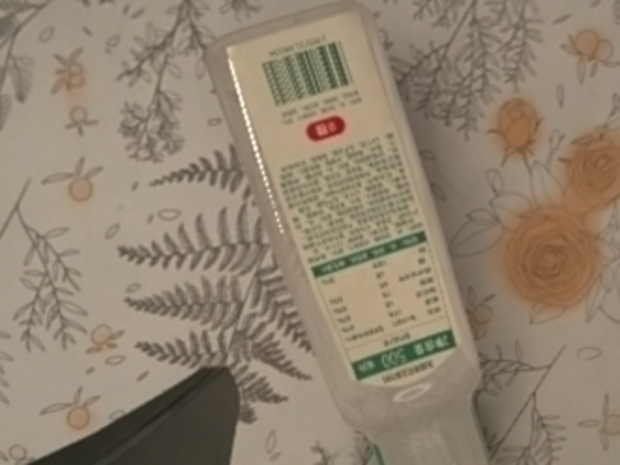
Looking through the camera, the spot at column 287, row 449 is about 0.299 meters away.
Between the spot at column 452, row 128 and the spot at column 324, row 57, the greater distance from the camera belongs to the spot at column 452, row 128.
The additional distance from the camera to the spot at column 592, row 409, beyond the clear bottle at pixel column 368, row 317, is 0.046 meters.
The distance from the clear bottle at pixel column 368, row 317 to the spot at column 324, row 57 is 0.085 meters.
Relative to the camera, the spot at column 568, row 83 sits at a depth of 0.297 meters.
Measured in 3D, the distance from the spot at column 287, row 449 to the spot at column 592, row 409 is 0.131 meters.
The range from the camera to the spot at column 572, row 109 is 0.297 meters.
